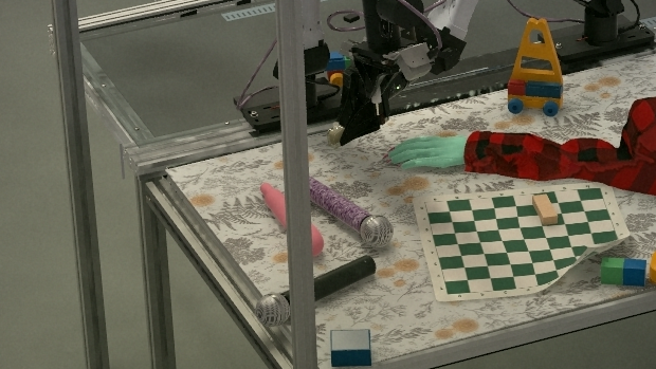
**Guess how far the black microphone at (x=362, y=270) is from the lens. Report lengths in cm.**
421 centimeters

**Where along the depth axis is the small nail polish bottle at (x=332, y=134), counting from the camera? Report lengths in cm.**
450 centimeters

**Could you estimate how far the purple glitter microphone at (x=377, y=228) is from the camera? Report lengths in cm.**
429 centimeters

**The colourful toy block vehicle at (x=530, y=91): less than 600 centimeters from camera? Return a boolean.**
true

**What's the camera's distance to pixel (x=153, y=350)? Report lengths in cm.**
480 centimeters

**Estimate the distance from the camera to pixel (x=226, y=262). Report lengths in cm.**
435 centimeters

